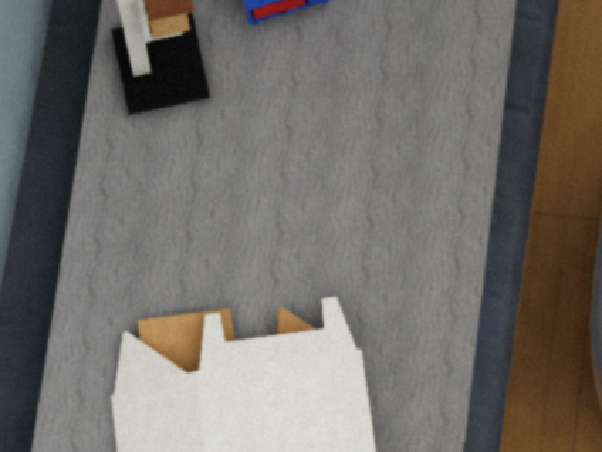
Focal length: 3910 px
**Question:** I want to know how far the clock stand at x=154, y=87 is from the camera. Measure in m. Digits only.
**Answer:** 4.69

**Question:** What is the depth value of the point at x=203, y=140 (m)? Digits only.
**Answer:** 4.68

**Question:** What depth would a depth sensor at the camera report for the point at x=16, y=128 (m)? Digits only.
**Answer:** 4.79

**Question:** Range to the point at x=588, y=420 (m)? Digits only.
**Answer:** 5.13

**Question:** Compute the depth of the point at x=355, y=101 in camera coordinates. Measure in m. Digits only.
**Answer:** 4.69

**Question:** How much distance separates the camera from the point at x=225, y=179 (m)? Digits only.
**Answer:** 4.66

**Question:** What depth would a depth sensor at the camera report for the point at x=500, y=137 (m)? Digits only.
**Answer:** 4.67

